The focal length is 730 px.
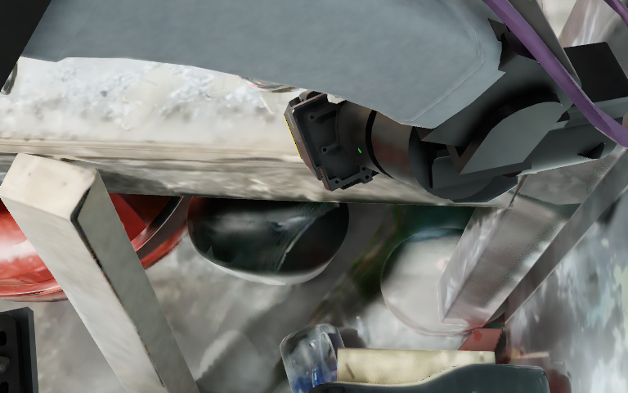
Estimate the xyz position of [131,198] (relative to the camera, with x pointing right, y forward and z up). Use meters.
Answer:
(-0.288, 1.154, -0.003)

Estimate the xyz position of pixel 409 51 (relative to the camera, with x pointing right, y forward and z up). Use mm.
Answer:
(34, 261, 51)

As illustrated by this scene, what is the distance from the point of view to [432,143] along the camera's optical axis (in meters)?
0.364

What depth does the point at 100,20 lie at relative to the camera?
193mm

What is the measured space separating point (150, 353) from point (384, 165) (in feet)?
1.456

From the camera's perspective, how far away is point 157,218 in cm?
105.7

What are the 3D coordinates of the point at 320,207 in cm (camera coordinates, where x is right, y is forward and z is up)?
(0.8, 100.9, -1.5)

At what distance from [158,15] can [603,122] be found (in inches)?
7.41

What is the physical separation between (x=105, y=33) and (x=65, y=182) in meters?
0.400

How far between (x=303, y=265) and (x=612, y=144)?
0.647m

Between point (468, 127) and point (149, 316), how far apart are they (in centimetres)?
50.2

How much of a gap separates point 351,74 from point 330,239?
0.760 metres

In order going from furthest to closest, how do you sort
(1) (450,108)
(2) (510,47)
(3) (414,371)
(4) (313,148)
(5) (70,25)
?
(3) (414,371) → (4) (313,148) → (1) (450,108) → (2) (510,47) → (5) (70,25)

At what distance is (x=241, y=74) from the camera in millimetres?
247

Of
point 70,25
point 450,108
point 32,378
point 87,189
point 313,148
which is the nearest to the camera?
point 70,25

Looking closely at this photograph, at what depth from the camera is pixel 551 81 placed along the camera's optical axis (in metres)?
0.300

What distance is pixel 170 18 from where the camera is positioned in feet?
0.676

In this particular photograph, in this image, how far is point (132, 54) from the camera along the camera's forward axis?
0.709 feet

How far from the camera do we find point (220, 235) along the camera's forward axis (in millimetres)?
1007

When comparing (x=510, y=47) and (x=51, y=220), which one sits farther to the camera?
(x=51, y=220)

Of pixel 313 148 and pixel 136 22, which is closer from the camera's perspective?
pixel 136 22

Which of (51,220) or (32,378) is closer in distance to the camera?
(32,378)

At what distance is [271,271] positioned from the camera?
102.0 cm
